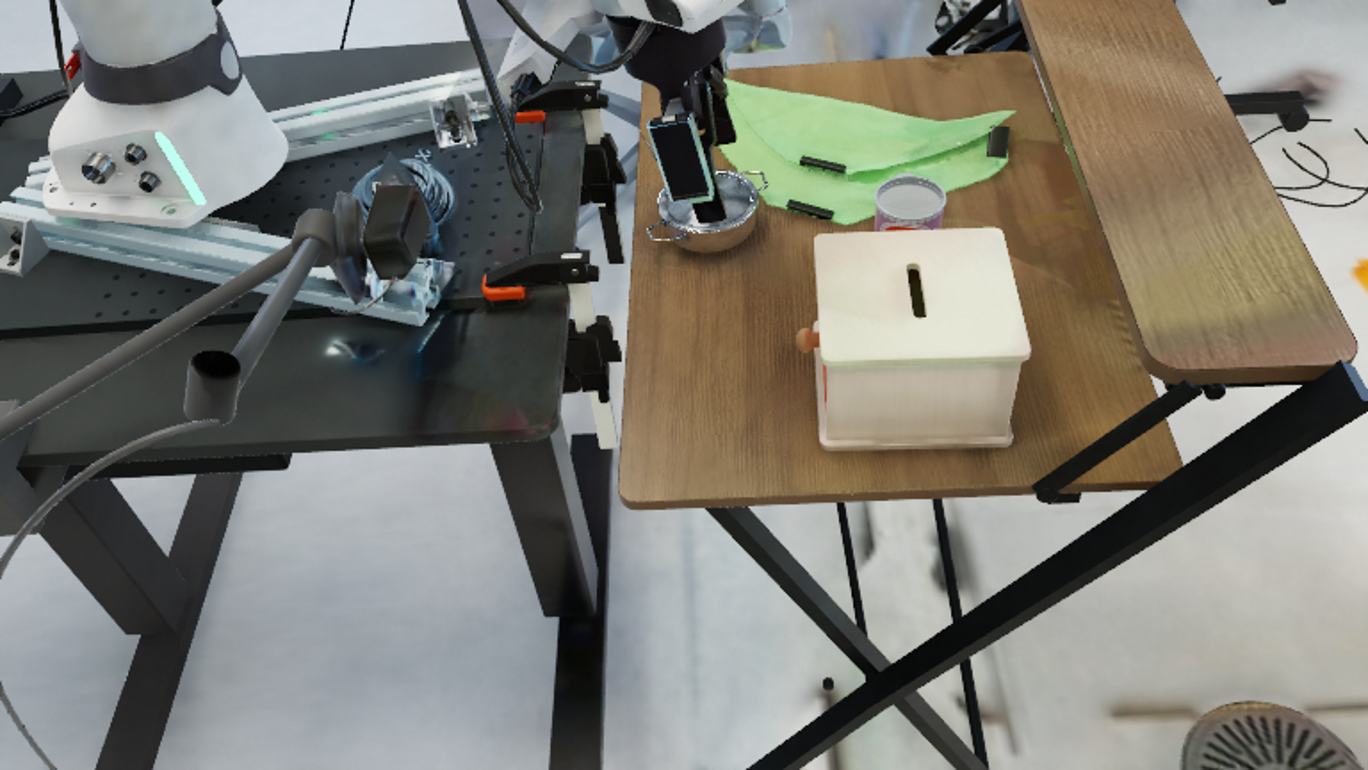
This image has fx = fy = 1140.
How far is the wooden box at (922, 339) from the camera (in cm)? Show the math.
Actual size ≈ 18.3 cm
Edge pixels: (798, 344), (1027, 336)
Size in the image = √((1027 - 798)² + (344 - 336)²) = 229 px
Distance = focal length × actual size / size in the image = 1140 × 18.3 / 229 = 91.1 cm
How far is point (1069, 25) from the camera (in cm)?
110.4
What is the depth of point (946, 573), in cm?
154.8
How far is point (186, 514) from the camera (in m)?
1.817
